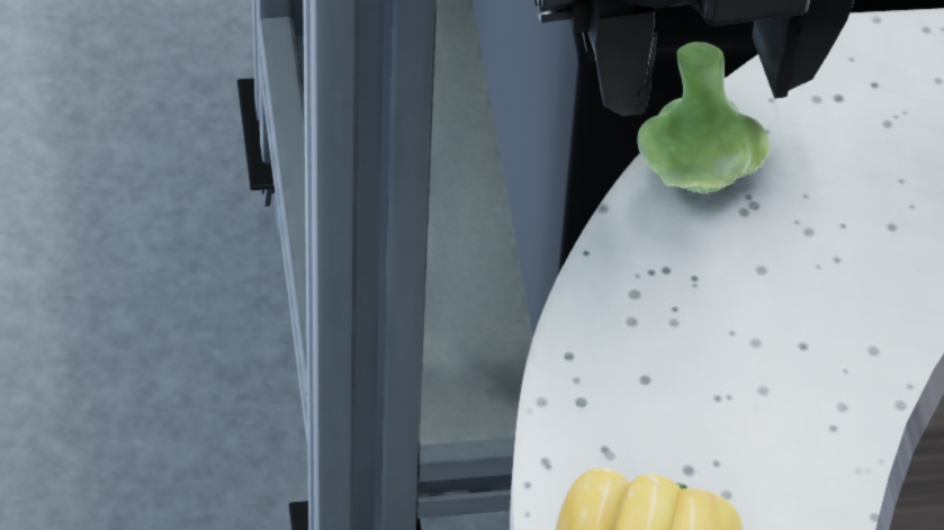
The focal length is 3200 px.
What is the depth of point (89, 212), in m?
1.604
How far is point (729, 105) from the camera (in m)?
0.909
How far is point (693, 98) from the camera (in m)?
0.902
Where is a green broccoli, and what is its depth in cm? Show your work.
Location: (710, 156)
Edges: (640, 151), (732, 101)
Apparent span = sqrt((732 - 640)**2 + (151 - 101)**2) = 105 px
Real span ~ 3.0 cm
Distance = focal length * real span / apparent span = 3200 * 3.0 / 105 = 91.4 cm
